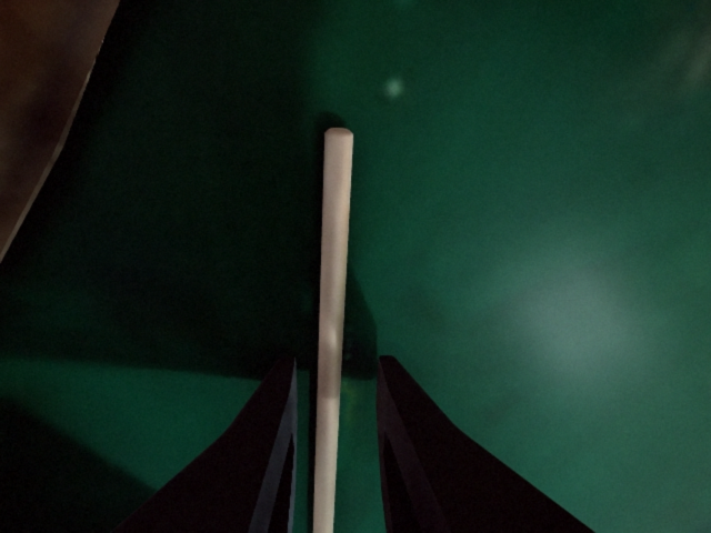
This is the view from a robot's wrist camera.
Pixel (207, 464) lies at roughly 71 mm from the camera.
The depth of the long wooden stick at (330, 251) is 104 mm.
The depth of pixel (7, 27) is 67 mm.
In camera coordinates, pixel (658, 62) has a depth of 98 mm.
